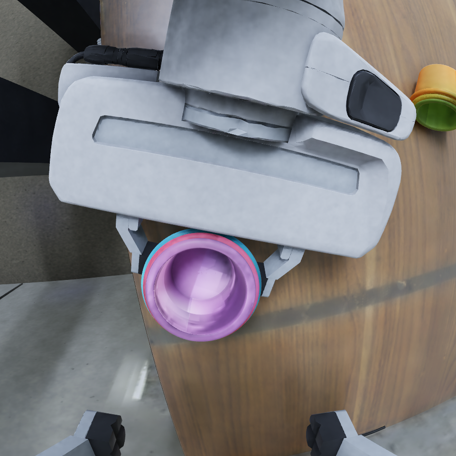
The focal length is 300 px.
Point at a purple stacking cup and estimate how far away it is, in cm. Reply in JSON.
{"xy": [214, 272], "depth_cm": 21.6}
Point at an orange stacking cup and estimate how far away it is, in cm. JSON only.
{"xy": [439, 76], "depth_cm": 19.2}
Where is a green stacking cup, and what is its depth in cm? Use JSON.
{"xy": [427, 109], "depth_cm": 23.0}
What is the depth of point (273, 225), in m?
0.161
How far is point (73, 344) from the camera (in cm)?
64.1
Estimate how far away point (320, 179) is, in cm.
15.2
